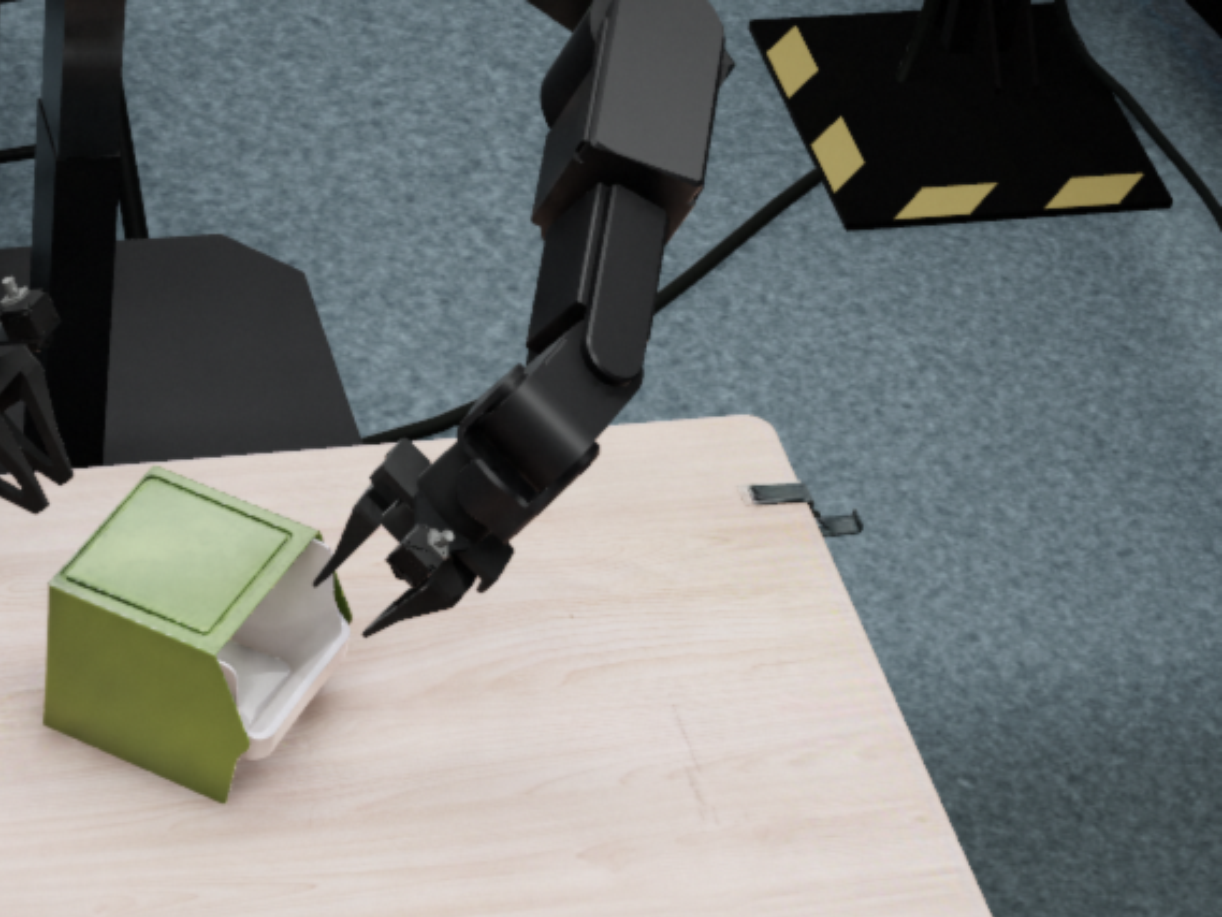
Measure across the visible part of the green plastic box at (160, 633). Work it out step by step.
Actual size ~ 18.5 cm
Edge pixels: (112, 755), (218, 489)
Size in pixels = sqrt((218 - 112)**2 + (755 - 489)**2) = 286 px
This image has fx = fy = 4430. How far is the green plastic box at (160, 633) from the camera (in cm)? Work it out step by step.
Distance from the camera = focal length * actual size / size in pixels = 4430 * 18.5 / 286 = 286.6 cm
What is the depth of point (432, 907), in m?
2.803
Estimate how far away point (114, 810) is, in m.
2.834
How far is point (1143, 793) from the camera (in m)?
3.852
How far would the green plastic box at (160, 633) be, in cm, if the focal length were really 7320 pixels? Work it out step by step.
Distance from the camera = focal length * actual size / size in pixels = 7320 * 18.5 / 286 = 473.5 cm
